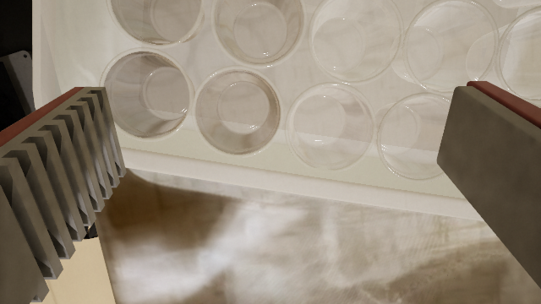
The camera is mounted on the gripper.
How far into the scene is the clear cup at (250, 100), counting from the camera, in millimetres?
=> 205 mm or so.
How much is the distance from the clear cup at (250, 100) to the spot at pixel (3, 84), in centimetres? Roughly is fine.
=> Roughly 64 cm.
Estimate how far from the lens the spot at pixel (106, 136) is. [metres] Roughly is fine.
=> The camera is 0.07 m from the spot at pixel (106, 136).
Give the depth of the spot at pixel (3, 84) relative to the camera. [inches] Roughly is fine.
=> Depth: 25 in.
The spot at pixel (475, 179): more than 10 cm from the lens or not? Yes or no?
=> no
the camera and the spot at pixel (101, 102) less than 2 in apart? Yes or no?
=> no
